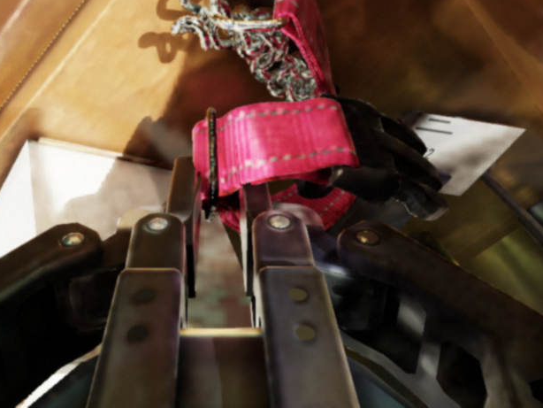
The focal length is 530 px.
The distance from the camera to the long thin dark rod is 30.9 centimetres.
To point right at the long thin dark rod, the image-frame shift for the gripper is down.
Centering the tool tip on the long thin dark rod calls for a sideways translation of 16.8 centimetres to the right.
